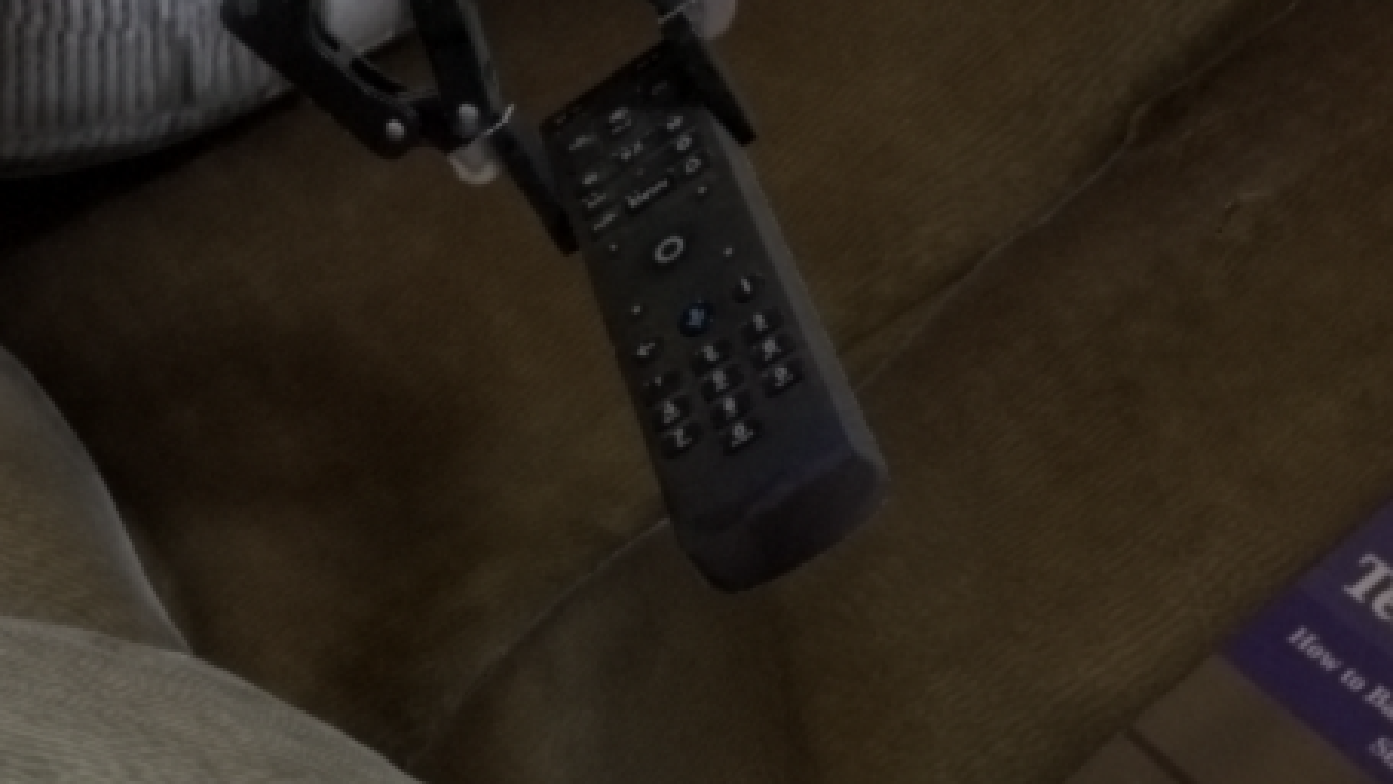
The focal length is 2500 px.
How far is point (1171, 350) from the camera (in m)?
0.659
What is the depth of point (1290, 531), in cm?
60.1
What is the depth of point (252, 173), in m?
0.899
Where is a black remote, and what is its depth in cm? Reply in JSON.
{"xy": [668, 228], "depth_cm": 60.6}
